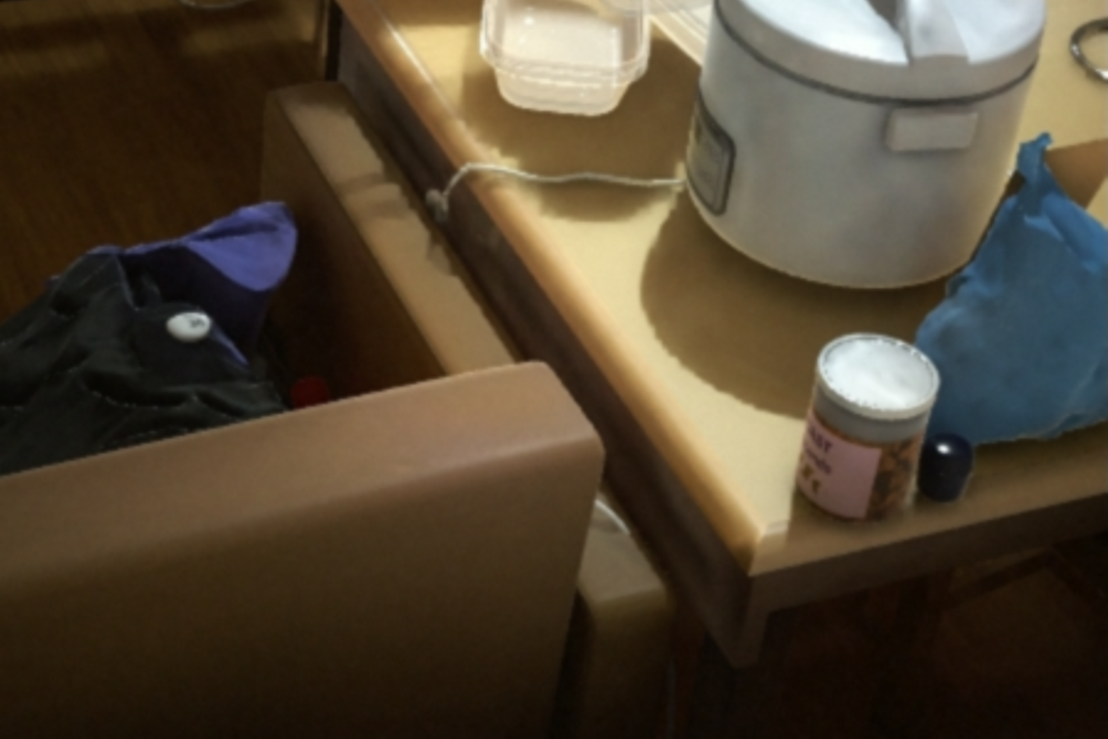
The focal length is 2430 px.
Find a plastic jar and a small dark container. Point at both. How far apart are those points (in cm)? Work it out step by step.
Plastic jar: pixel (860, 429), depth ≈ 173.8 cm
Small dark container: pixel (936, 456), depth ≈ 179.5 cm
Offset in the image plane ≈ 6.9 cm
Depth offset = 179.5 - 173.8 = 5.7 cm
Distance = √(offset in the image plane² + depth offset²) = √(6.9² + 5.7²) = 8.9 cm
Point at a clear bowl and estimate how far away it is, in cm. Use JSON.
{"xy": [648, 3], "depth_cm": 214.7}
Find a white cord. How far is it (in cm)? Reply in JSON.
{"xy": [437, 210], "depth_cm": 218.8}
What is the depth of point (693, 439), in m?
1.85
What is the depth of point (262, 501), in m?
1.66
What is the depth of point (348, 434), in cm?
172.0
